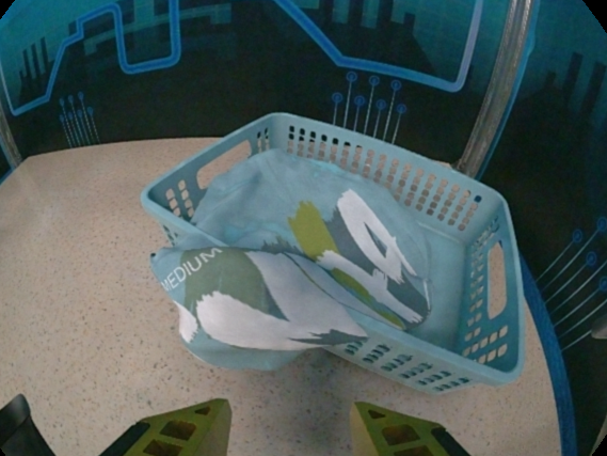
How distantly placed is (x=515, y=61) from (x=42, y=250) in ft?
2.48

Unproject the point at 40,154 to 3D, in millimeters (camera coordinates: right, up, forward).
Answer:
(-728, 212, 405)

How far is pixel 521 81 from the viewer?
259 millimetres

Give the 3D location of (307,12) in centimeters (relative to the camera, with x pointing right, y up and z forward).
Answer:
(0.8, 31.2, 27.3)

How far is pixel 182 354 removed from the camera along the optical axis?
0.17 metres

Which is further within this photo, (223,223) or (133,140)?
(133,140)

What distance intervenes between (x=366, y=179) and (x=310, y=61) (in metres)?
0.21

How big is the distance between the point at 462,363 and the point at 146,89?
1.780 ft

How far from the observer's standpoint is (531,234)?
0.27 metres

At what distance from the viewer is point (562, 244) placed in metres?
0.21

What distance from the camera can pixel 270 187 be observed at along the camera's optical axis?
0.23 meters

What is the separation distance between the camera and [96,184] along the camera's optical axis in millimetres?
311

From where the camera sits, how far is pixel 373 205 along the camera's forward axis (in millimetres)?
248

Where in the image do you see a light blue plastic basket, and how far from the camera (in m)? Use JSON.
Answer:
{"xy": [426, 358], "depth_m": 0.105}

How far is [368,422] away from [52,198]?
0.52 metres

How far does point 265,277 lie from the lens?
106 millimetres

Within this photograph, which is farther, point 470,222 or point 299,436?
point 470,222

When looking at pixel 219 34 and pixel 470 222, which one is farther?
pixel 219 34
